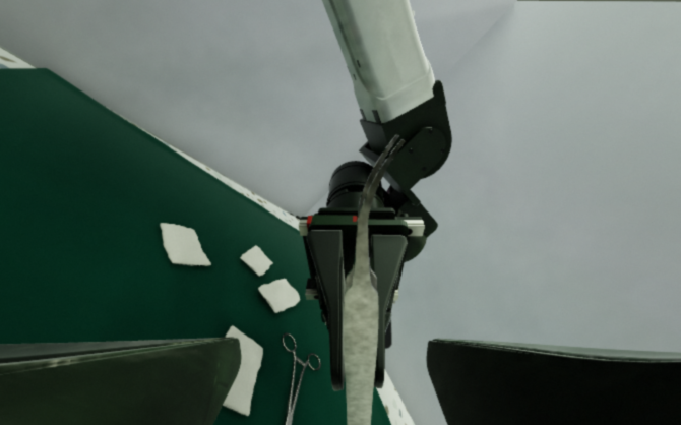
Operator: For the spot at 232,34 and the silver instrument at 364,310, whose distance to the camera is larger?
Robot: The spot at 232,34.
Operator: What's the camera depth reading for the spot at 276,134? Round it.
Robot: About 0.64 metres.
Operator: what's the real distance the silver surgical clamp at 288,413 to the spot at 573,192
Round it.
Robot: About 0.58 metres.
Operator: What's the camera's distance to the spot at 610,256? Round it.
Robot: About 0.36 metres.
